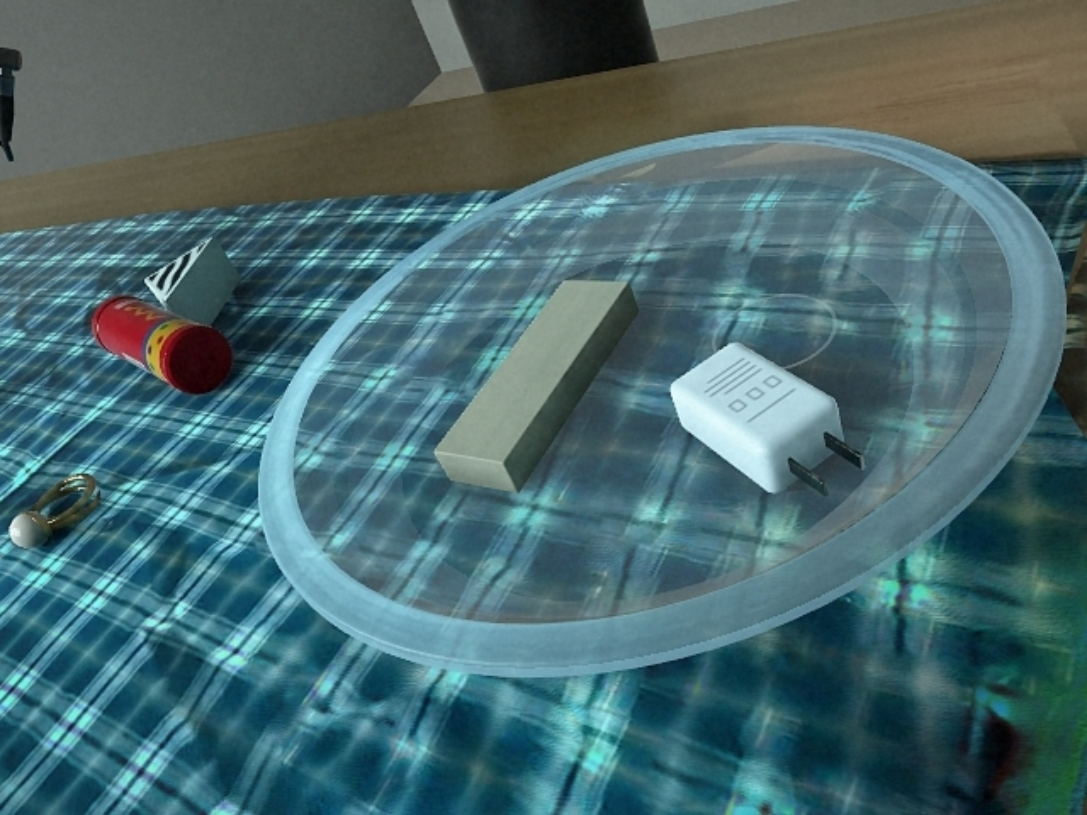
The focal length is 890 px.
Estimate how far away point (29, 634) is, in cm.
30.2
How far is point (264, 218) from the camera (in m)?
0.527
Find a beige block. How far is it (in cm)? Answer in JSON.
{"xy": [547, 386], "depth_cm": 28.0}
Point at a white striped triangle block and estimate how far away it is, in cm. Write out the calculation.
Position in the image: (206, 277)
Edges: (179, 258), (217, 315)
Size in the image = √((217 − 179)² + (315 − 258)²) = 69 px
Physical size ≈ 3.4 cm
Depth = focal length × physical size ÷ size in the image = 890 × 3.4 ÷ 69 = 43.9 cm
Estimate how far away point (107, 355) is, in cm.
45.7
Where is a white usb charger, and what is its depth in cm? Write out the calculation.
Position in the image: (744, 399)
Edges: (736, 466), (802, 380)
Size in the image = √((802 − 736)² + (466 − 380)²) = 108 px
Physical size ≈ 2.9 cm
Depth = focal length × physical size ÷ size in the image = 890 × 2.9 ÷ 108 = 23.9 cm
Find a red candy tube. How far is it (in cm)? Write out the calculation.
Position in the image: (209, 355)
Edges: (147, 371), (176, 314)
Size in the image = √((176 − 147)² + (371 − 314)²) = 64 px
Physical size ≈ 2.8 cm
Depth = focal length × physical size ÷ size in the image = 890 × 2.8 ÷ 64 = 38.9 cm
